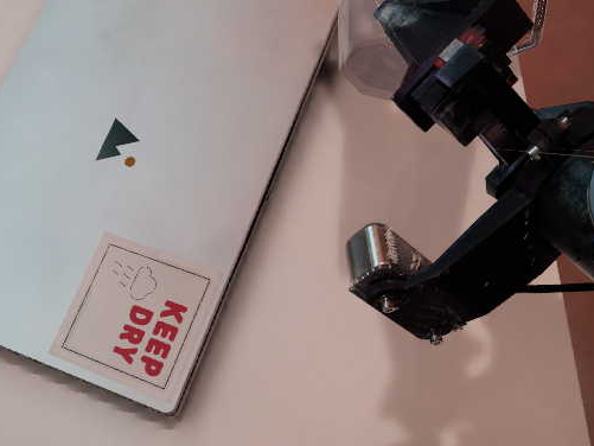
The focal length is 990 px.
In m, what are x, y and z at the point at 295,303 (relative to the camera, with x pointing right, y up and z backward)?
(-0.001, -0.052, -0.660)

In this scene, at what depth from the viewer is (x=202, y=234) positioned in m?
0.663

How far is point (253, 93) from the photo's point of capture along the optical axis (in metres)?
0.696

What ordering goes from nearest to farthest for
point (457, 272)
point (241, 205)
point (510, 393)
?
point (457, 272), point (510, 393), point (241, 205)

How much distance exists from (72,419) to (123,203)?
147 millimetres

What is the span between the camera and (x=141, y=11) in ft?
2.418

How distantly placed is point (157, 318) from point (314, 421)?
0.387 ft

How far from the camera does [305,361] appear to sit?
64.5cm

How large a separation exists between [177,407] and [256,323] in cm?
7.5

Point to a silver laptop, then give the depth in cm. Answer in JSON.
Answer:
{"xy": [125, 74], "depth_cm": 71.8}

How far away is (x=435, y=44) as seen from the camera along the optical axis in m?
0.430

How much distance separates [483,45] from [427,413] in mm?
301

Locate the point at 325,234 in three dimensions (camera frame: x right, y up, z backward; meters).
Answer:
(0.019, -0.007, -0.675)

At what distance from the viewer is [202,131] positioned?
0.691 metres

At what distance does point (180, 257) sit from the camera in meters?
0.659

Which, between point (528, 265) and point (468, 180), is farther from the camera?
point (468, 180)

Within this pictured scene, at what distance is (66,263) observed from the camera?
0.669m

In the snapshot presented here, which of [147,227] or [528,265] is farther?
[147,227]
